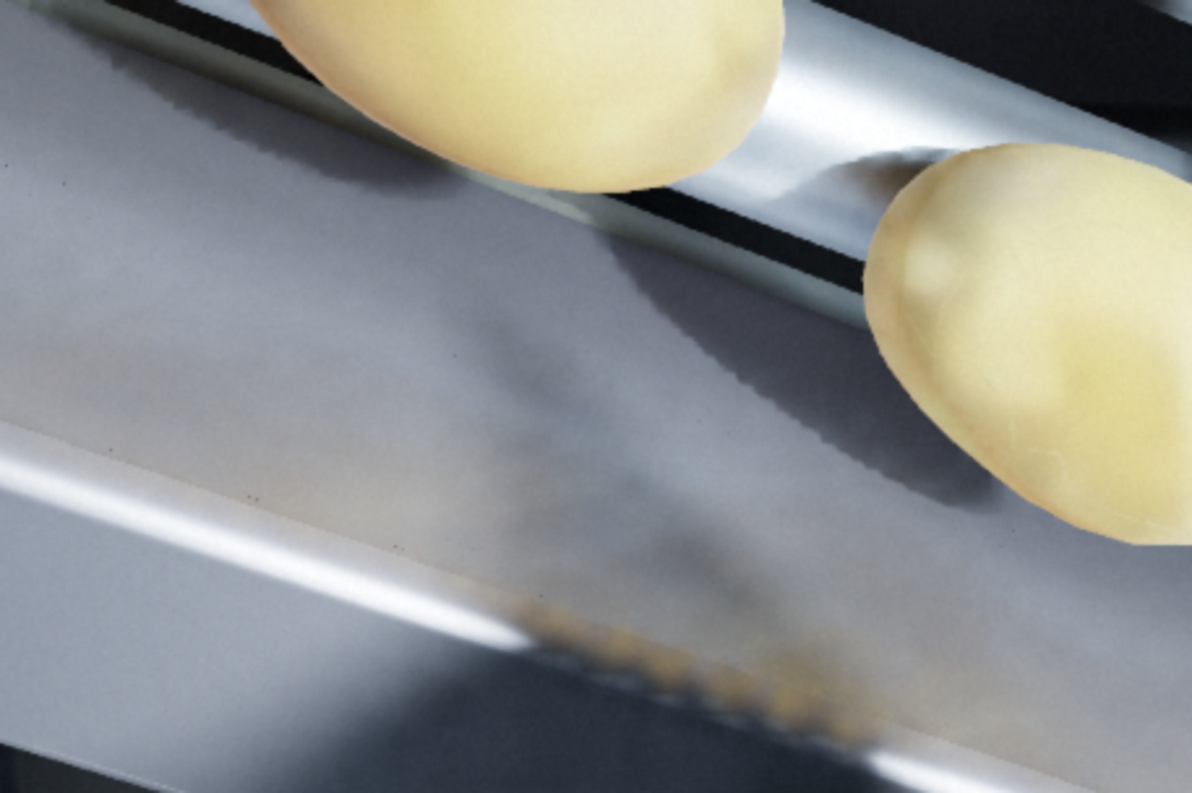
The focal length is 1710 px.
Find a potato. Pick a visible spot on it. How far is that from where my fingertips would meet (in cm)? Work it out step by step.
Where the fingertips would meet: at (643, 637), depth ≈ 8.3 cm
Potato: at (1010, 262), depth ≈ 13.2 cm
Ahead = object depth - fingertip depth = 13.2 - 8.3 = 4.9 cm
Right of the fingertips ≈ 3.4 cm
Down from the fingertips ≈ -2.4 cm
Total distance = √(ahead² + right² + down²) = √(4.9² + 3.4² + (-2.4)²) = 6.4 cm
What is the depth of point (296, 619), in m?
0.12
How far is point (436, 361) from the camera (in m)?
0.15
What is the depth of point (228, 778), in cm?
12.7
